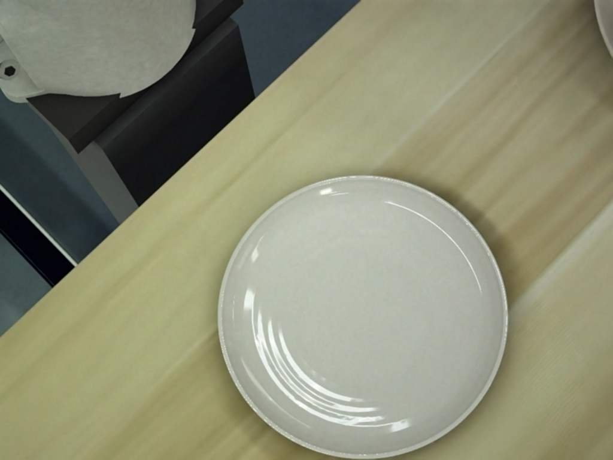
**Question:** Checking: how far is the grey plate at (388, 291) from my camera right now?
[A] 3253 millimetres
[B] 341 millimetres
[C] 723 millimetres
[D] 1534 millimetres
**Answer:** C

**Question:** How far apart, point to point, are point (426, 333) and the grey plate at (388, 291)?
[A] 181 millimetres
[B] 84 millimetres
[C] 18 millimetres
[D] 39 millimetres
**Answer:** D

**Question:** Between point (492, 112) and point (9, 291), which is further from where the shot was taken?
[A] point (492, 112)
[B] point (9, 291)
**Answer:** B

**Question:** Of the two, point (263, 50) and point (426, 333), which one is farther back?
[A] point (426, 333)
[B] point (263, 50)
**Answer:** B

